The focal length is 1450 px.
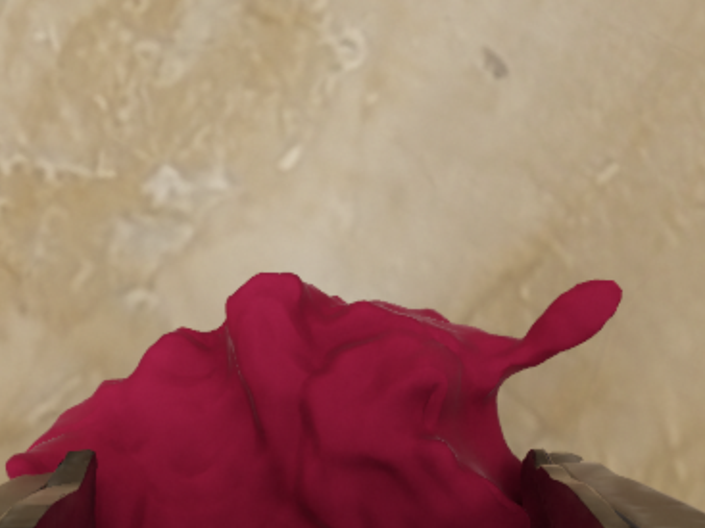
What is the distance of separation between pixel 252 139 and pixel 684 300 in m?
0.072

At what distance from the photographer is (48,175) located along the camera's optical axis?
22.7 centimetres

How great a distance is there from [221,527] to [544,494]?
31 mm

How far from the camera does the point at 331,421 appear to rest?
138 millimetres

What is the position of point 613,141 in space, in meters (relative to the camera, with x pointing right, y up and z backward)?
(0.042, 0.020, -0.231)

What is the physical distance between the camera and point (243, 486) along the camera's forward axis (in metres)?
0.142

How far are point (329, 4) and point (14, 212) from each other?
61mm

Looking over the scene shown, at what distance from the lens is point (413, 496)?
0.444 feet

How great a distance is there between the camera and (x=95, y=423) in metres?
0.144

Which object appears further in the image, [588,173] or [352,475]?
[588,173]

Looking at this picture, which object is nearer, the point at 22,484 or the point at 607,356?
the point at 22,484

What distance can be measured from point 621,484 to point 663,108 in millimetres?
121

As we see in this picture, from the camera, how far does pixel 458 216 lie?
0.749 ft

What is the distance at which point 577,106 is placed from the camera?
23.2 cm

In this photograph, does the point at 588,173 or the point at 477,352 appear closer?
the point at 477,352

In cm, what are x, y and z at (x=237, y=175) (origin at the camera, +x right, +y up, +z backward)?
(-1.8, 1.4, -22.8)

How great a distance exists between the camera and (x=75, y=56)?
0.231 meters

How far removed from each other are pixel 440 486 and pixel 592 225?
10.2cm

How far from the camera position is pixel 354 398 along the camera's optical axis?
139 mm

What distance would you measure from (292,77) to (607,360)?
6.7 centimetres

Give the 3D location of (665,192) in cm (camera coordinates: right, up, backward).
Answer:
(4.9, 1.1, -23.0)
